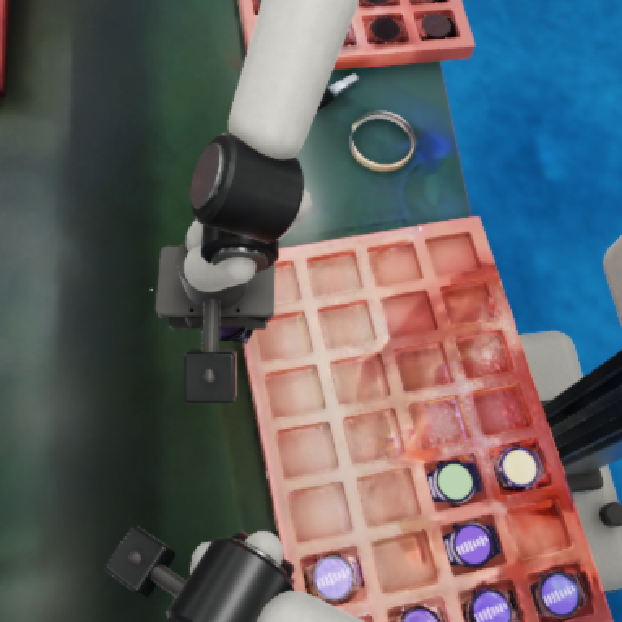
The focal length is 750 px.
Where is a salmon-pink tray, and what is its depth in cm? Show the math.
Position in the image: (437, 372)
Opposite edges: (271, 497), (543, 409)
Apparent size = √((543 - 271)² + (497 - 409)²) = 286 px
Actual size ≈ 29.7 cm
Distance = focal length × actual size / apparent size = 750 × 29.7 / 286 = 77.9 cm
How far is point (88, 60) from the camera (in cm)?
96.1
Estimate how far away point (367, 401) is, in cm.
77.7
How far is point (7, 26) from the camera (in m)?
0.951
